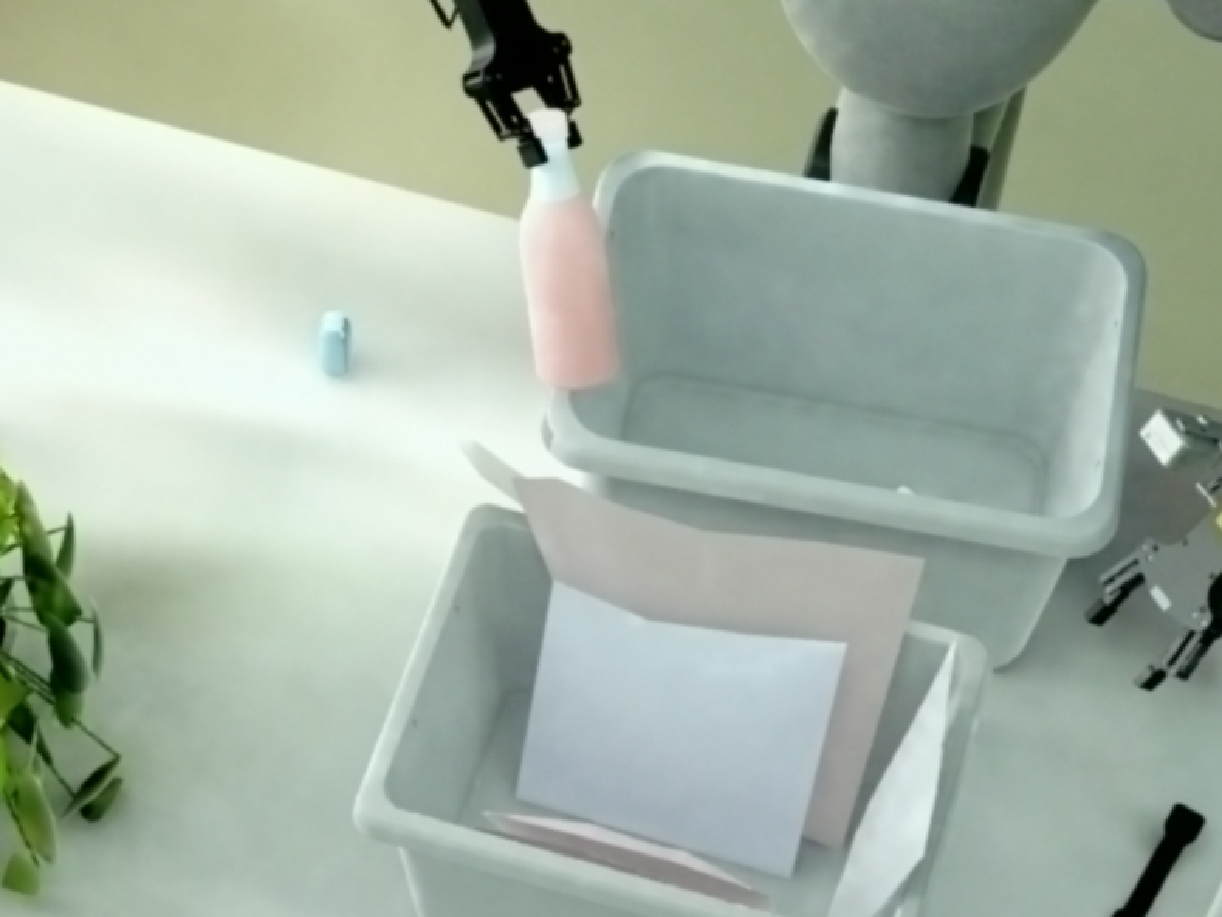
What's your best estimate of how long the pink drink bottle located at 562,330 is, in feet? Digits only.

0.6

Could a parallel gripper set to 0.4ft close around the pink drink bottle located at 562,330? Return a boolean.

true

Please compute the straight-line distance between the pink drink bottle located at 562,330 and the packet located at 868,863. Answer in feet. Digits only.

1.5

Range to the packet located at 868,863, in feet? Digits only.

7.4

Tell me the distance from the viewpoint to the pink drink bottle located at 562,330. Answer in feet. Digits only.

7.4

